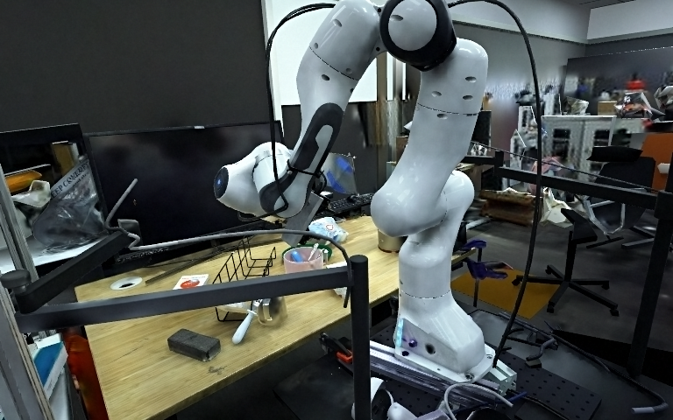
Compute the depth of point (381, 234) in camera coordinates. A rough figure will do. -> 135 centimeters.
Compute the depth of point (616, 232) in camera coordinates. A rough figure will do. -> 198 centimeters.
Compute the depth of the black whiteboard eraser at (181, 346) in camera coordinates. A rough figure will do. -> 84 centimeters.
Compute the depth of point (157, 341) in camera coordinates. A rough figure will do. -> 90 centimeters.
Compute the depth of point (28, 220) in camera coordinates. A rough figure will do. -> 130 centimeters.
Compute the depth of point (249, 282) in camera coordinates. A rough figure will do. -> 49 centimeters.
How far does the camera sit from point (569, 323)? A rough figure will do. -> 212 centimeters.
